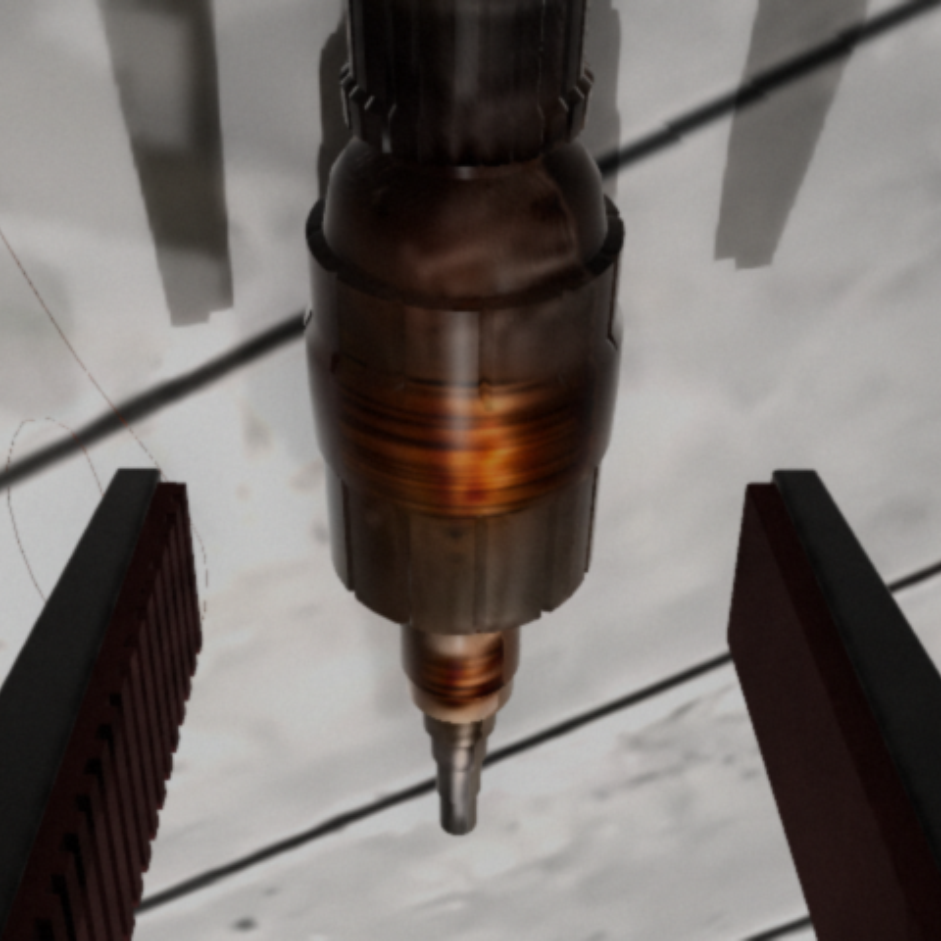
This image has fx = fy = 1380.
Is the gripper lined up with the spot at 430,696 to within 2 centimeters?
no
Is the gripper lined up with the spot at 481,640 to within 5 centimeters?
yes
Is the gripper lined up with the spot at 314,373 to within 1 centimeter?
no
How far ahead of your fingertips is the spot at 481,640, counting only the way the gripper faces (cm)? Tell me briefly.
Around 1.3 centimeters forward.
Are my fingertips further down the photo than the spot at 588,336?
Yes.
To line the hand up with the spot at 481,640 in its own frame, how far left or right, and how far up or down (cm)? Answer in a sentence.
Shift 0.3 centimeters right and 2.3 centimeters down.
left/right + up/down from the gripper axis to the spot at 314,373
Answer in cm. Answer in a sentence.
Go 1.7 centimeters left and 1.9 centimeters up.
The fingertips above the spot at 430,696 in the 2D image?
Yes.
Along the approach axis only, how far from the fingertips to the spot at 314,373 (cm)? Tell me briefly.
0.6 centimeters from the fingertips.
